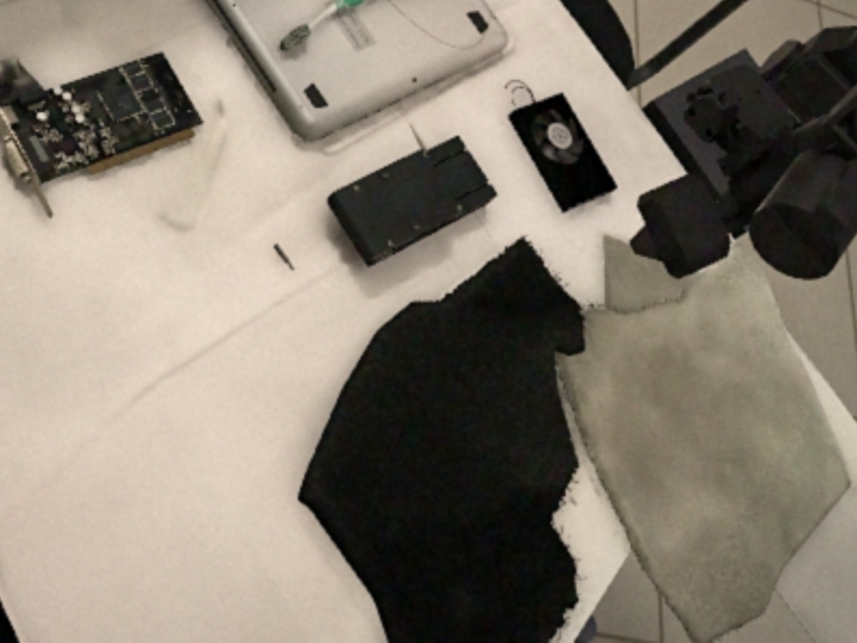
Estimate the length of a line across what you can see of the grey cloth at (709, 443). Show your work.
True span ≈ 29.4 cm
Edge pixels: (625, 241), (772, 595)
Span in the image = √((772 - 625)² + (595 - 241)²) = 383 px
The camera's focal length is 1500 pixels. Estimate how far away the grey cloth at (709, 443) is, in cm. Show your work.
Depth = focal length × true span / span in the image = 1500 × 29.4 / 383 = 115.1 cm
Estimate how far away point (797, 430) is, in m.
1.209
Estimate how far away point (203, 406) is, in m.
0.999
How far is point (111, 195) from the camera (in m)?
1.036
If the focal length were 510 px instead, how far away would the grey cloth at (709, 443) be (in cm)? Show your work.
Depth = focal length × true span / span in the image = 510 × 29.4 / 383 = 39.1 cm
